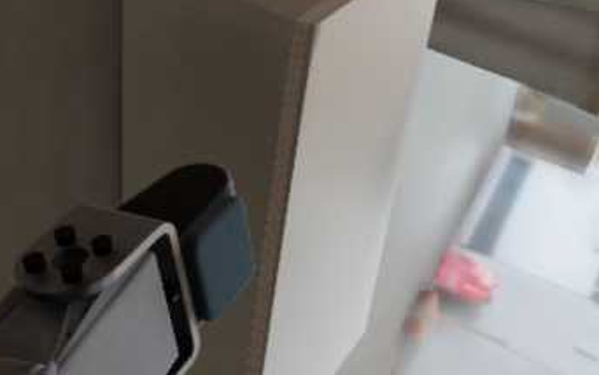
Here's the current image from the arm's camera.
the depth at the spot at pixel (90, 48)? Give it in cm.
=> ~50.5 cm
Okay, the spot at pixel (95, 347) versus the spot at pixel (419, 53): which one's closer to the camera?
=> The spot at pixel (95, 347)
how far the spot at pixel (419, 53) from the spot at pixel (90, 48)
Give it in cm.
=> ~19.4 cm
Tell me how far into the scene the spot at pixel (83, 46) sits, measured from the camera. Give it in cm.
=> ~50.7 cm
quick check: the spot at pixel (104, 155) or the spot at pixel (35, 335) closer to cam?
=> The spot at pixel (35, 335)
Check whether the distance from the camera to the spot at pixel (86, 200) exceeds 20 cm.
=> Yes
